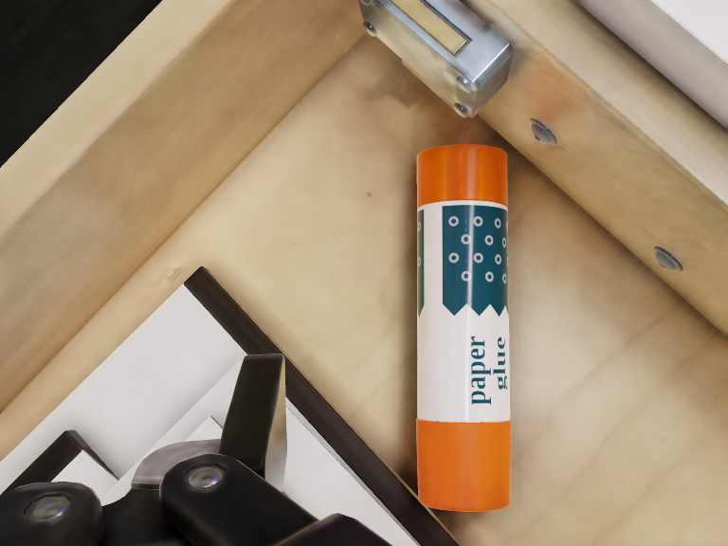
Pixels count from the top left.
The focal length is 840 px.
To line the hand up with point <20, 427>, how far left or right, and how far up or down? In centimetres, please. 13.7 centimetres to the left and 6.3 centimetres down, roughly.
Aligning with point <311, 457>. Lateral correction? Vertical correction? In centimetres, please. 4.2 centimetres to the left and 6.0 centimetres down to line up with point <311, 457>.
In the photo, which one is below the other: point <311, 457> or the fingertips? In the photo, point <311, 457> is below the fingertips.
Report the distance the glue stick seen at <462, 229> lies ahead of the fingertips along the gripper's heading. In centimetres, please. About 7.3 centimetres.
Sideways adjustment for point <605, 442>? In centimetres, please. Maybe 4.7 centimetres to the right.
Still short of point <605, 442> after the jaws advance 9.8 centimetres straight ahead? No.
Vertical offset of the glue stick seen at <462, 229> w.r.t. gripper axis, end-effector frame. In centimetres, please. Just 0.6 centimetres up.
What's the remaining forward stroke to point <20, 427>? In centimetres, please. Estimated 8.6 centimetres.
